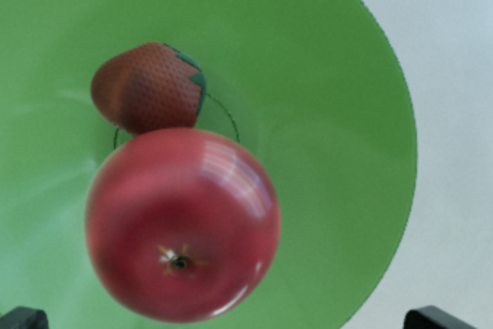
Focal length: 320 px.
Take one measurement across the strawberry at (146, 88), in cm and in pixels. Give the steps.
Real size ≈ 4.8 cm
Opposite edges: (90, 97), (206, 79)
Size in the image = √((206 − 90)² + (97 − 79)²) = 117 px
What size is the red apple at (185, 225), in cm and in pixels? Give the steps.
Real size ≈ 6.4 cm
Opposite edges: (81, 225), (280, 225)
Size in the image = 280 − 81 = 199 px
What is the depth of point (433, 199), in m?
0.19
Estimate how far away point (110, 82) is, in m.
0.12
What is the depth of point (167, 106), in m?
0.12
